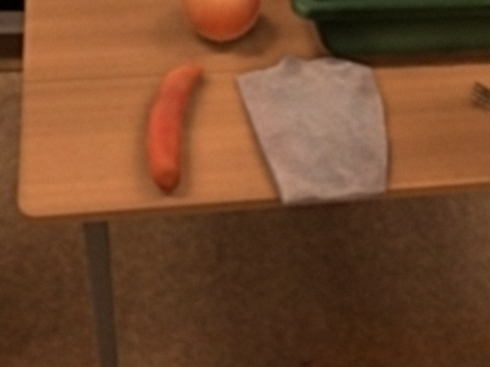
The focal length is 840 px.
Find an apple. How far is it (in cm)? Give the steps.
Position in the image: (234, 2)
Edges: (181, 0), (260, 0)
Apparent size = 260 - 181 = 79 px
True size ≈ 6.9 cm
Depth = focal length * true size / apparent size = 840 * 6.9 / 79 = 73.4 cm
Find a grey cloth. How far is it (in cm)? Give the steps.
Position in the image: (302, 145)
Edges: (253, 133), (383, 120)
Apparent size = sqrt((383 - 253)^2 + (133 - 120)^2) = 131 px
True size ≈ 11.2 cm
Depth = focal length * true size / apparent size = 840 * 11.2 / 131 = 71.8 cm
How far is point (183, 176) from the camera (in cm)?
65.7
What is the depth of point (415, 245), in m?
1.195
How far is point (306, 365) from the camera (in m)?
1.064
